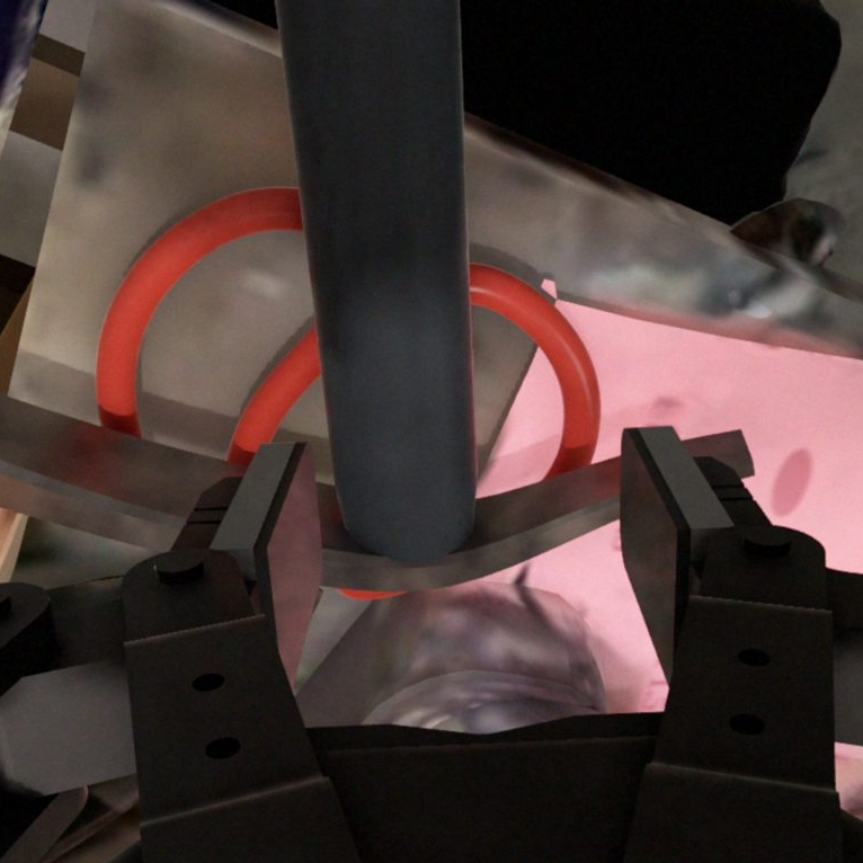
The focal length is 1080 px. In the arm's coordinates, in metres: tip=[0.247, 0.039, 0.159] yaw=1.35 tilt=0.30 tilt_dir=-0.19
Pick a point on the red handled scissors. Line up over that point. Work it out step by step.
Red handled scissors: at (274, 201)
Where the gripper would land: (457, 297)
Error right in the picture ≈ -0.036 m
Error up in the picture ≈ 0.010 m
Picture right, in the arm's axes = (cos(yaw), sin(yaw)) = (cos(1.35), sin(1.35)) = (0.219, 0.976)
Picture up, in the arm's axes = (-sin(yaw), cos(yaw)) = (-0.976, 0.219)
Move = error right × picture right + error up × picture up = -0.036 × (0.219, 0.976) + 0.010 × (-0.976, 0.219) = (-0.018, -0.033) m
Target = tip + move = (0.247, 0.039) + (-0.018, -0.033) = (0.229, 0.006) m
Distance to move = √((-0.018)² + (-0.033)²) = 0.038 m
Lined up before moving (within 0.02 m)? 0.038 ≥ 0.02, so no
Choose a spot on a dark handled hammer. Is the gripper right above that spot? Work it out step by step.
Dark handled hammer: at (421, 442)
Where the gripper would land: (457, 297)
Error right in the picture ≈ -0.009 m
Error up in the picture ≈ -0.030 m
Picture right, in the arm's axes = (cos(yaw), sin(yaw)) = (cos(1.35), sin(1.35)) = (0.219, 0.976)
Picture up, in the arm's axes = (-sin(yaw), cos(yaw)) = (-0.976, 0.219)
Move = error right × picture right + error up × picture up = -0.009 × (0.219, 0.976) + (-0.030) × (-0.976, 0.219) = (0.027, -0.015) m
Target = tip + move = (0.247, 0.039) + (0.027, -0.015) = (0.274, 0.024) m
Distance to move = √(0.027² + (-0.015)²) = 0.031 m
Lined up (within 0.02 m)? 0.031 ≥ 0.02, so no
